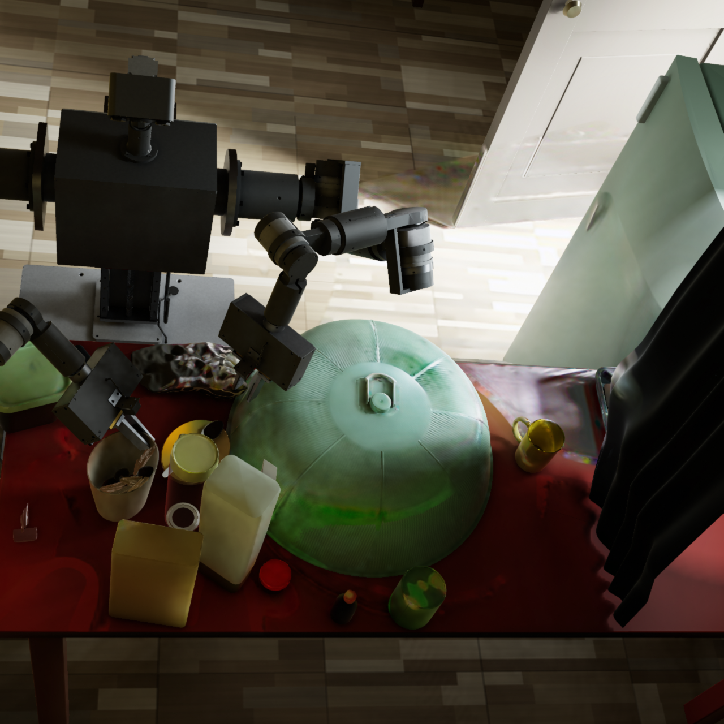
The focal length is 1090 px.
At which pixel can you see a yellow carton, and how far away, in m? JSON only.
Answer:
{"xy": [145, 570], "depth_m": 1.671}

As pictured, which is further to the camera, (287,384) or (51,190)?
(51,190)

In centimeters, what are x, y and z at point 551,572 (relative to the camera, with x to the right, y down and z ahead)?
(36.2, 40.2, 206.9)

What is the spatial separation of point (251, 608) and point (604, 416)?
840 mm

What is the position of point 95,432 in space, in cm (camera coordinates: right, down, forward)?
(-43.6, 11.6, 177.5)

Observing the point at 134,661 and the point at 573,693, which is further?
the point at 573,693

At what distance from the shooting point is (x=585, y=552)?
2.108 m

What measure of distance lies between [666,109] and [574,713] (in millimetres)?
1513

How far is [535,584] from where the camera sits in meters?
2.048

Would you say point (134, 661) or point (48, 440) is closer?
point (48, 440)

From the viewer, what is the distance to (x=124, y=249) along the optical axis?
208.5cm

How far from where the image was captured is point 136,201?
1.976 m

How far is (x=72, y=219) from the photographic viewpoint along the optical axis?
78.87 inches

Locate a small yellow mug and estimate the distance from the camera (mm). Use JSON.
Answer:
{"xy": [542, 436], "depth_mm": 2188}

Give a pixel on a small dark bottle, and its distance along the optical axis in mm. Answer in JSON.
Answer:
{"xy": [339, 612], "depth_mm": 1885}

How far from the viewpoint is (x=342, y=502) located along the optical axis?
1.905 m

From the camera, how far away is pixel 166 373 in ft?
6.841

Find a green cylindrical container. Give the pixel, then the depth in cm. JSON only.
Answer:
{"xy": [420, 582], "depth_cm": 189.4}

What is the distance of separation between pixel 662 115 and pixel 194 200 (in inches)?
41.60

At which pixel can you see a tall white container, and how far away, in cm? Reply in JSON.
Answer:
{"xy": [226, 533], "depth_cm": 172.7}

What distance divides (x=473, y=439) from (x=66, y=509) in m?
0.749

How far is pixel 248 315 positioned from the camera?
180.1cm
